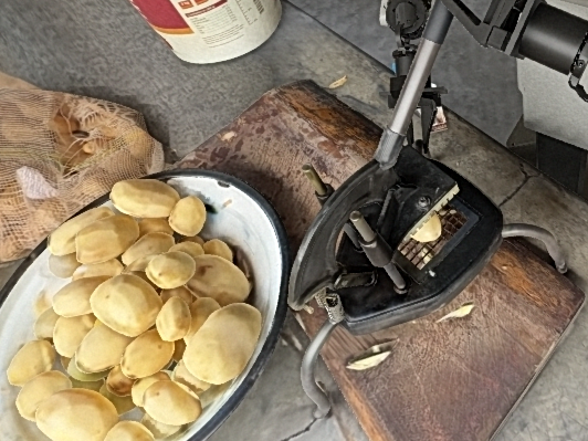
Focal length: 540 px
Between the long handle located at (436, 34) and the black fry cutter located at (364, 279), which is at greater depth?
My answer is the black fry cutter.
depth of the peeled potato located at (137, 364)
Estimated at 0.842 m.
Estimate how far from the lens the surface at (347, 213) is.
0.595 m or so.
Is the surface at (517, 403) more distant from the camera than 1.3 m?
No.
Is the surface at (186, 4) further back in the scene than the surface at (202, 270)?
Yes.
What's the depth to the surface at (237, 240)?
Depth: 0.987 m.
